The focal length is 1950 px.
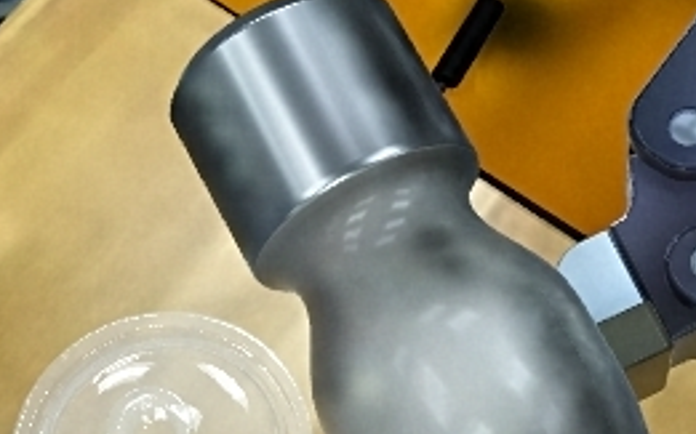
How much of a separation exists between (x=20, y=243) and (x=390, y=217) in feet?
1.550

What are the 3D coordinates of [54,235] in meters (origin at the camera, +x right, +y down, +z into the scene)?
(-0.096, 0.006, 0.650)

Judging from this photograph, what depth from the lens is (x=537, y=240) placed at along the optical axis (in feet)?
2.086

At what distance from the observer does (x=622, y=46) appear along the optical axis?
151.4 cm

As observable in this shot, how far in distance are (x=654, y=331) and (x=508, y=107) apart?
49.44 inches

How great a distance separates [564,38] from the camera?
1521mm

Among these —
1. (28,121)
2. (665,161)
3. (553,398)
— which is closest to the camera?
(553,398)

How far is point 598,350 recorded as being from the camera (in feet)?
0.601

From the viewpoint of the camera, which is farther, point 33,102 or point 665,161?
point 33,102

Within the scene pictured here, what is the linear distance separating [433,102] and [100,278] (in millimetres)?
455

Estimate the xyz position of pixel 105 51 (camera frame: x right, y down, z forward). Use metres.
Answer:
(-0.083, -0.057, 0.679)

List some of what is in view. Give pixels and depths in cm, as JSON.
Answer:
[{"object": "hammer", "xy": [361, 163], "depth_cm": 18.9}]

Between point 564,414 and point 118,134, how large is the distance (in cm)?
49.9

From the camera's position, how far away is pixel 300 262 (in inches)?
7.65

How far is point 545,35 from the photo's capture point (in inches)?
59.96

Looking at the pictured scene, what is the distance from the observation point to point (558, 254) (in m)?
0.633

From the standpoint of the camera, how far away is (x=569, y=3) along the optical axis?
1.534 metres
